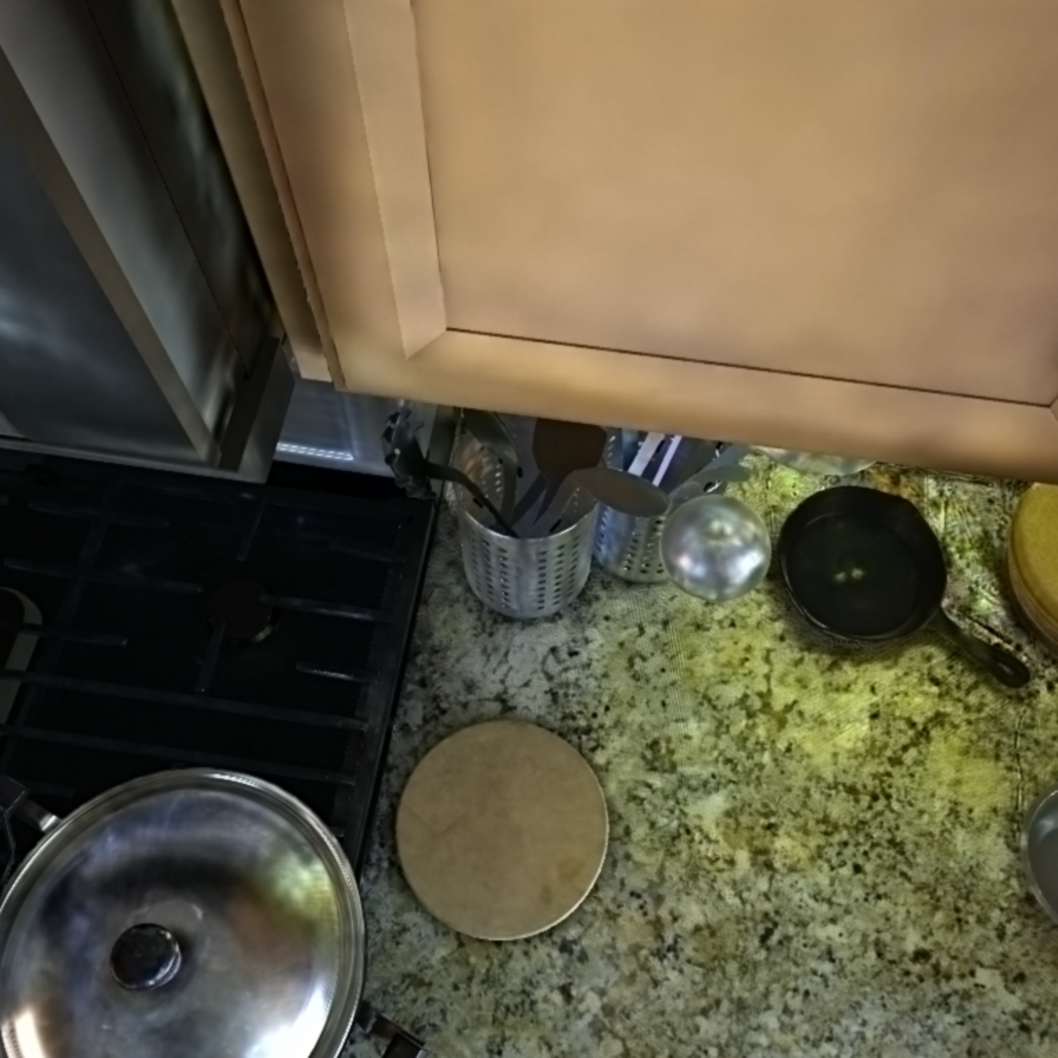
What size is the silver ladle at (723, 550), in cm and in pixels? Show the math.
Physical size: about 8.0 cm
Edge pixels: (665, 526), (766, 569)
Size in pixels = sqrt((766 - 665)^2 + (569 - 526)^2) = 110 px
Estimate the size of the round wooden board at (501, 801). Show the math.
Physical size: about 17.9 cm
Edge pixels: (501, 720), (501, 940)
Size in pixels = 940 - 720 = 220 px
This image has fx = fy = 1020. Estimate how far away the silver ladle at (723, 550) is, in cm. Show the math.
Depth = focal length * physical size / size in pixels = 1020 * 8.0 / 110 = 74.2 cm
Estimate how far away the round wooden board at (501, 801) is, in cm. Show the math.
Depth = focal length * physical size / size in pixels = 1020 * 17.9 / 220 = 83.0 cm
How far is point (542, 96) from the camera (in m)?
0.299
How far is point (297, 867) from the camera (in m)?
0.737
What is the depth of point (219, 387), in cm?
40.4
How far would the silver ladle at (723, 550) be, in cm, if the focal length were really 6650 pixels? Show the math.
Depth = focal length * physical size / size in pixels = 6650 * 8.0 / 110 = 483.6 cm
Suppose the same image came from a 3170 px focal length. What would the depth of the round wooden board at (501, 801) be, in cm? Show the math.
Depth = focal length * physical size / size in pixels = 3170 * 17.9 / 220 = 257.9 cm
